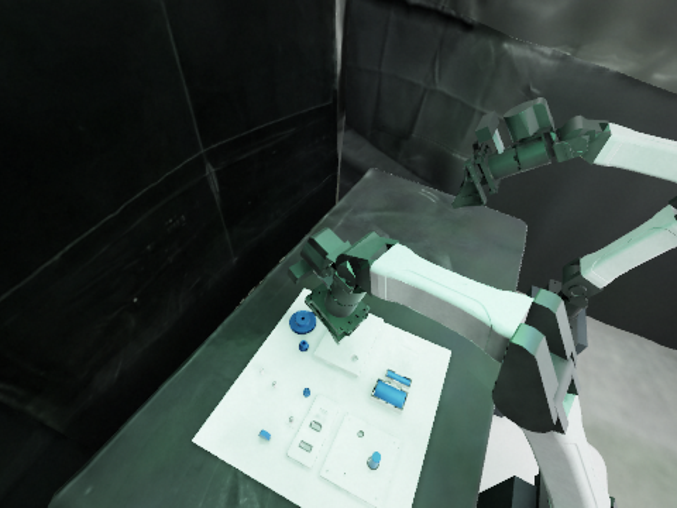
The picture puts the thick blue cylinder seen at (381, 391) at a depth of 0.626 m.
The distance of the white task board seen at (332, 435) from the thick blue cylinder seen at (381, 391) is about 0.119 m.
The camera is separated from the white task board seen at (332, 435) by 0.598 m.
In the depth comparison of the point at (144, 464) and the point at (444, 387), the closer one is the point at (144, 464).
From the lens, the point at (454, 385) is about 0.674 m away.
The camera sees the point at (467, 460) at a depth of 0.580 m.
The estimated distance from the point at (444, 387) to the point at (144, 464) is 0.564 m.
